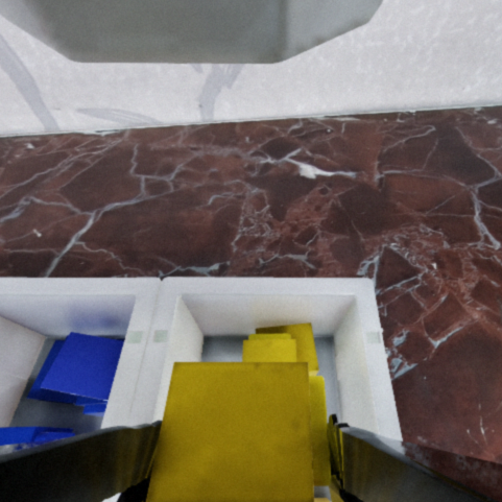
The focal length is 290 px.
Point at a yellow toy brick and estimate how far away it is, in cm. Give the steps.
Position in the image: (207, 439)
Opposite edges: (159, 433), (327, 433)
Span in the image = 327 - 159 = 168 px
Real span ≈ 4.3 cm
Distance from the camera = focal length · real span / span in the image = 290 · 4.3 / 168 = 7.4 cm
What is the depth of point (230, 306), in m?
0.173
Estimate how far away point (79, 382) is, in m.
0.159
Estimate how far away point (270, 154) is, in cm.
33.8
